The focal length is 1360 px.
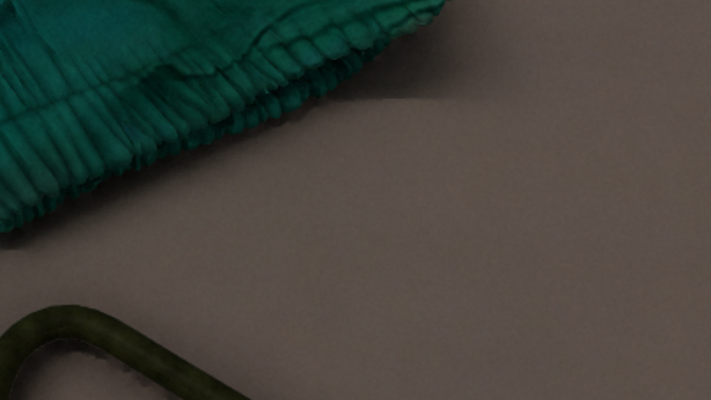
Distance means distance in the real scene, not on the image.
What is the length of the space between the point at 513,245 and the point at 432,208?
1.2 centimetres

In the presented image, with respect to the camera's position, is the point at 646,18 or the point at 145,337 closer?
the point at 145,337

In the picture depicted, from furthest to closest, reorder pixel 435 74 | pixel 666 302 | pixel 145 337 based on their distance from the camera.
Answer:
pixel 435 74 → pixel 666 302 → pixel 145 337

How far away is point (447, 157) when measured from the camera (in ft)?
0.637

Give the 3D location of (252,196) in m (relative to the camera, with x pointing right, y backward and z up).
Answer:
(-0.014, -0.185, 0.000)

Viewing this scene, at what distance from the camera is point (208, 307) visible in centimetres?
17.3

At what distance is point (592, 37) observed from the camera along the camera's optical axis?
214 mm

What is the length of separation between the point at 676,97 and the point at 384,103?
4.6 centimetres

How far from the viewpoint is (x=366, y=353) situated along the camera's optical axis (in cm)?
17.1

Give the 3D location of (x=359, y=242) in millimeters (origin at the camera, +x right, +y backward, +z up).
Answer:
(1, -182, -6)

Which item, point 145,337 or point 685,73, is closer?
point 145,337

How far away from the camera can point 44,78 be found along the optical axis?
0.175m

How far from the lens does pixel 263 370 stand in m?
0.168

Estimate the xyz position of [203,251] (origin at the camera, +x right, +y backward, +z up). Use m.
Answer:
(-0.020, -0.178, -0.007)

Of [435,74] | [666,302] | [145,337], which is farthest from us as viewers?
[435,74]

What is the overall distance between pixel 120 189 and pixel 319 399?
0.135ft

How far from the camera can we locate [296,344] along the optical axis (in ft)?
0.560

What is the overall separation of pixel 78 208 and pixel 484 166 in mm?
57

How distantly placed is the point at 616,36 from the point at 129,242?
0.283 ft

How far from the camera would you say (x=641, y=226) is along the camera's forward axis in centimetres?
19.0

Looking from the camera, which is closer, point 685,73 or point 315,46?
point 315,46

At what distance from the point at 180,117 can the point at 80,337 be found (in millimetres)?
34

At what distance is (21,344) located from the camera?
15.9cm
